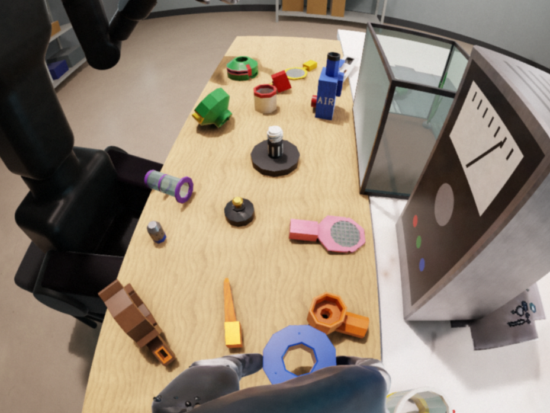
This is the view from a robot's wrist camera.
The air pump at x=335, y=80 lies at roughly 40.6 centimeters from the camera.
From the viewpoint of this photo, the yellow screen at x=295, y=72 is 55.3 centimeters away.
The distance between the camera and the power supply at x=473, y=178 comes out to 16.3 centimeters.
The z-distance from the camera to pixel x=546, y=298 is 25.2 centimeters.
